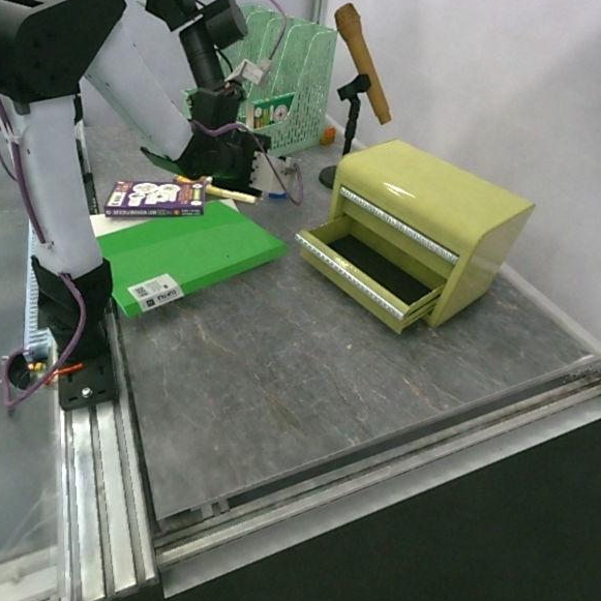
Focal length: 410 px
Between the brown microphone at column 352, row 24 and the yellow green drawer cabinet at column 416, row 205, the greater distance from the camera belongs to the brown microphone.
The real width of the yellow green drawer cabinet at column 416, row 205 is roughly 13 in.
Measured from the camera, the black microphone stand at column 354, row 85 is 34 in away.
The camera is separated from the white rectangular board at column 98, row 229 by 32 in.
